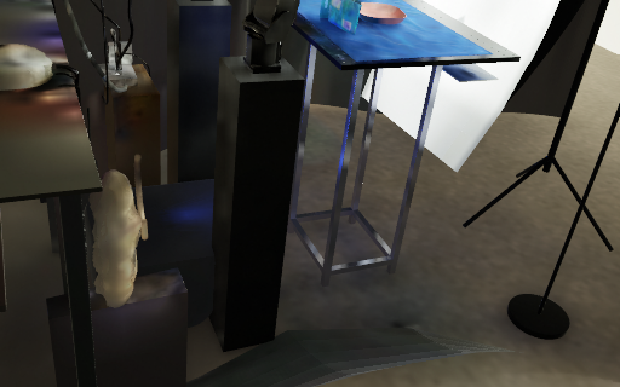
Comparing how far the pink dish at 389,15 and the lumpy cream container at 124,218 are from the camera, the farther is the pink dish.
The estimated distance from the blue packet at 349,19 to the lumpy cream container at 124,218 is 0.77 meters.
Of the spot at 268,4 and the blue packet at 349,19, the camera is farther from the blue packet at 349,19.
As the crow flies, the spot at 138,331 to the pink dish at 389,15 is 1.06 meters.
From the look of it, the spot at 231,259 is 1.54 meters from the camera.
The distance separating the spot at 269,88 and the spot at 231,259 is roughly 0.43 meters.
Between the spot at 138,331 and the spot at 435,9, the one that lies farther from the camera is the spot at 435,9.
